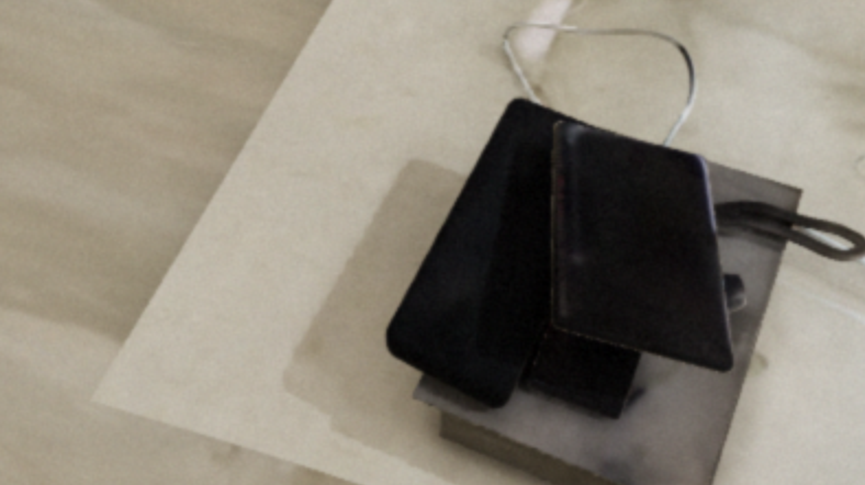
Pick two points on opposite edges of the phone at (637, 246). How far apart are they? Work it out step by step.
True size: about 8.9 cm
Edges: (551, 246), (717, 246)
Size in pixels = 717 - 551 = 166 px
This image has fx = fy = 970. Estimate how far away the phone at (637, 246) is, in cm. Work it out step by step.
Distance = focal length * true size / size in pixels = 970 * 8.9 / 166 = 52.0 cm
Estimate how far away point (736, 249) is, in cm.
56.4
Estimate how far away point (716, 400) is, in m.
0.514
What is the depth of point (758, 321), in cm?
53.7
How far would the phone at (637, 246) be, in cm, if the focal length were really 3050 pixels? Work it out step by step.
Distance = focal length * true size / size in pixels = 3050 * 8.9 / 166 = 163.5 cm
